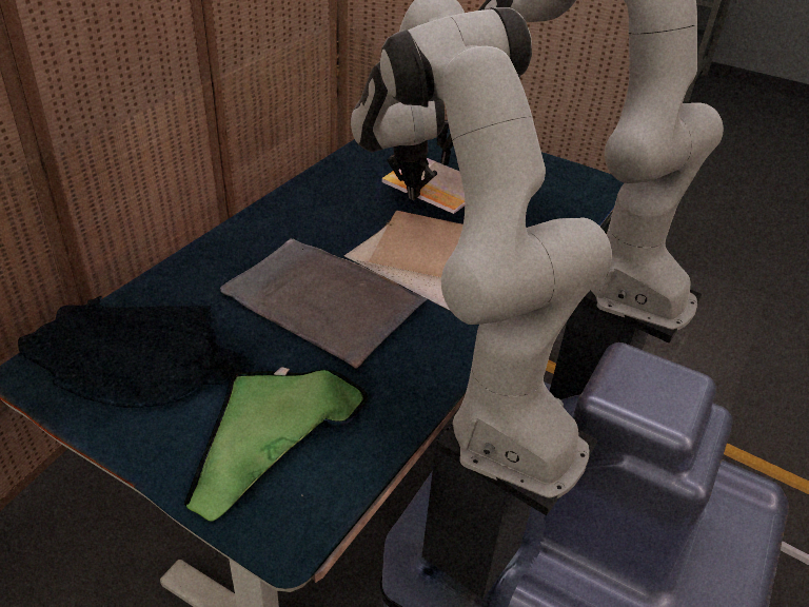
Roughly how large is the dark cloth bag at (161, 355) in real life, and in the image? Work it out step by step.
Real size ≈ 39.6 cm
Endpoints: (18, 343), (241, 363)
Size in pixels = sqrt((241 - 18)^2 + (363 - 343)^2) = 224 px
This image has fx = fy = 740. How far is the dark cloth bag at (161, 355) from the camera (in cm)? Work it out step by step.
Distance from the camera = focal length * real size / size in pixels = 740 * 39.6 / 224 = 130.8 cm
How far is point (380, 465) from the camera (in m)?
1.17
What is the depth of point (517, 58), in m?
1.04
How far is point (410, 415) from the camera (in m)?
1.25
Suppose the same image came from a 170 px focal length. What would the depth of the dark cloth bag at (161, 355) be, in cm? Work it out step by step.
Distance from the camera = focal length * real size / size in pixels = 170 * 39.6 / 224 = 30.1 cm
